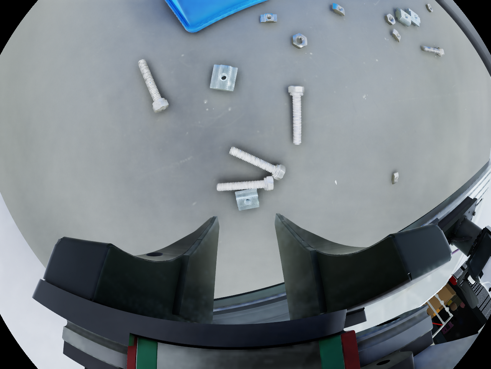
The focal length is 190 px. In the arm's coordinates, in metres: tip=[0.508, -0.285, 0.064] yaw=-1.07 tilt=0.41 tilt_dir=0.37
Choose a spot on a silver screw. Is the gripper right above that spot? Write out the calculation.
Silver screw: pixel (269, 180)
Spot straight below the gripper: (244, 193)
Error right in the picture ~ 0.021 m
Error up in the picture ~ 0.012 m
Picture right, in the arm's axes = (cos(yaw), sin(yaw)) = (cos(-1.07), sin(-1.07)) = (0.480, -0.877)
Picture up, in the arm's axes = (-sin(yaw), cos(yaw)) = (0.877, 0.480)
Move = error right * picture right + error up * picture up = 0.021 * (0.480, -0.877) + 0.012 * (0.877, 0.480) = (0.021, -0.013) m
Target = tip + move = (0.508, -0.285) + (0.021, -0.013) = (0.529, -0.298) m
Length of the move = sqrt(0.021**2 + (-0.013)**2) = 0.025 m
Lined up (within 0.02 m)? 0.025 >= 0.02, so no
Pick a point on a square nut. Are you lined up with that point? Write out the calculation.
Square nut: pixel (218, 76)
Spot straight below the gripper: (244, 193)
Error right in the picture ~ -0.016 m
Error up in the picture ~ 0.100 m
Picture right, in the arm's axes = (cos(yaw), sin(yaw)) = (cos(-1.07), sin(-1.07)) = (0.480, -0.877)
Picture up, in the arm's axes = (-sin(yaw), cos(yaw)) = (0.877, 0.480)
Move = error right * picture right + error up * picture up = -0.016 * (0.480, -0.877) + 0.100 * (0.877, 0.480) = (0.080, 0.062) m
Target = tip + move = (0.508, -0.285) + (0.080, 0.062) = (0.588, -0.223) m
Length of the move = sqrt(0.080**2 + 0.062**2) = 0.101 m
Lined up (within 0.02 m)? 0.101 >= 0.02, so no
